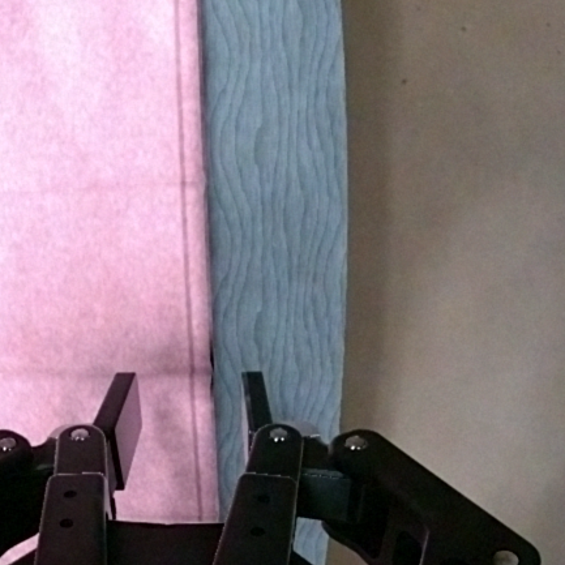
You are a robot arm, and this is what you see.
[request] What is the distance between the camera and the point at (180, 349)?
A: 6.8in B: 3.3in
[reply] A
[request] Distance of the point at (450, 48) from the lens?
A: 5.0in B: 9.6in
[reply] B
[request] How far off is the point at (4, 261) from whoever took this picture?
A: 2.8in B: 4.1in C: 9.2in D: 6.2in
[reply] D
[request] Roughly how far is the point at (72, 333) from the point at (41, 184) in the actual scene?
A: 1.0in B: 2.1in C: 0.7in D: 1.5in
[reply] B
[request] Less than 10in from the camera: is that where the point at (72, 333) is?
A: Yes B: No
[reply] A
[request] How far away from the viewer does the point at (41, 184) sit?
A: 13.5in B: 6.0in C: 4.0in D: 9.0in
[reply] B
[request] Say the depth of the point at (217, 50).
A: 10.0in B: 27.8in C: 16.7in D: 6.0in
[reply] D
